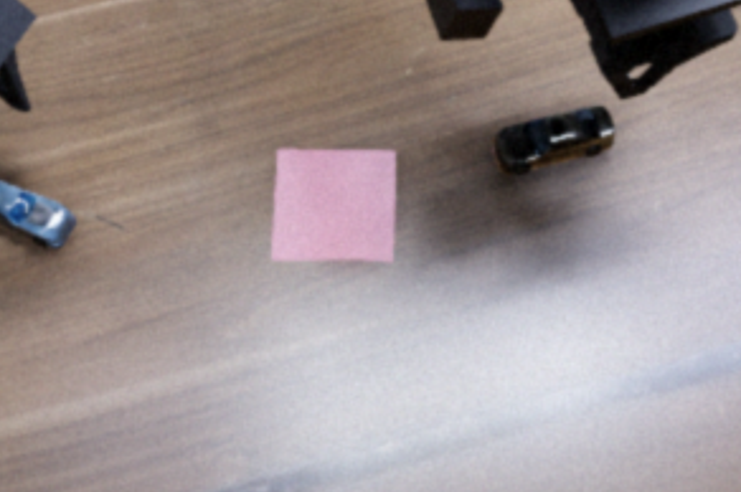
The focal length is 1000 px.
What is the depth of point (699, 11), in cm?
45.2
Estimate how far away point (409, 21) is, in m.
0.675
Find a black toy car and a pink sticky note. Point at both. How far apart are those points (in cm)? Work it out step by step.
Black toy car: at (574, 138), depth ≈ 61.3 cm
Pink sticky note: at (361, 196), depth ≈ 63.1 cm
Difference in the image plane ≈ 13.4 cm
Depth difference = 63.1 - 61.3 = 1.8 cm
Total distance = sqrt(difference in the image plane^2 + depth difference^2) = sqrt(13.4^2 + 1.8^2) = 13.5 cm
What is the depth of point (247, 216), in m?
0.633
